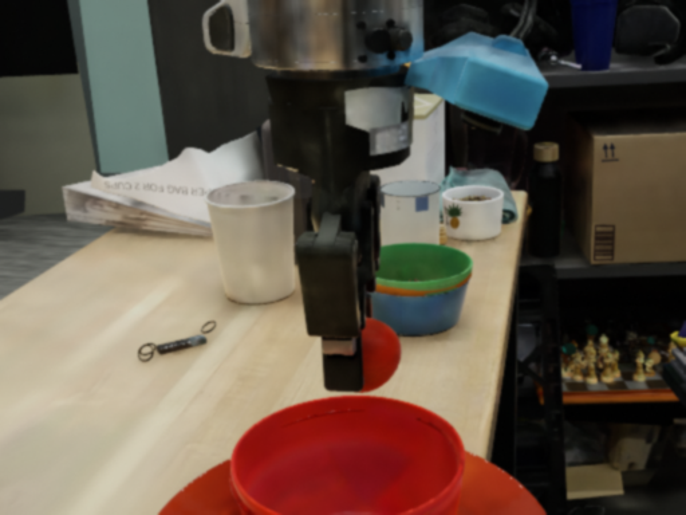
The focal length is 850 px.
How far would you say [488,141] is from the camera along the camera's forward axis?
2076mm

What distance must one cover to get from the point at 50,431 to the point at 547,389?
111.6 cm

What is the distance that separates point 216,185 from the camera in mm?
1199

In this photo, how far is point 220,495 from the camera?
58.9cm

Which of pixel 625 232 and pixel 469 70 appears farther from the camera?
pixel 625 232

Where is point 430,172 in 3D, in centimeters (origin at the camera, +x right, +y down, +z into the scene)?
(12.6, -12.2, 122.9)

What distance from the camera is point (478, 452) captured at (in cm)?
65.7

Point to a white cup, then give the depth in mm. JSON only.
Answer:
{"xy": [245, 221], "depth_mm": 916}

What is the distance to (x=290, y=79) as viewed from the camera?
0.416 m

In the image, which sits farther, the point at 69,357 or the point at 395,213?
the point at 395,213

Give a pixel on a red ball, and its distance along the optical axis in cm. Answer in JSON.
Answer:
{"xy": [377, 334], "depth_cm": 47.3}

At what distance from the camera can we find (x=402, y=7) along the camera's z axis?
401 millimetres

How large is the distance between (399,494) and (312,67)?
0.304m

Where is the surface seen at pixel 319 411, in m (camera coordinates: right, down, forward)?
(-0.016, 0.102, 0.569)

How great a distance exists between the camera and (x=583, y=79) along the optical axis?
5.256 ft

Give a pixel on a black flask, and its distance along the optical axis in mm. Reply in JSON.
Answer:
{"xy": [545, 236], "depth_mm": 1748}

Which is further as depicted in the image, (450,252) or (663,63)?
(663,63)

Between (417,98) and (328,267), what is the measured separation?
914 millimetres

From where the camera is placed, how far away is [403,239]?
1017 mm

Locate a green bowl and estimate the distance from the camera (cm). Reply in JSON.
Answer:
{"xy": [450, 264], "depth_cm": 91.4}

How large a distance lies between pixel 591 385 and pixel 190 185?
101.6 cm
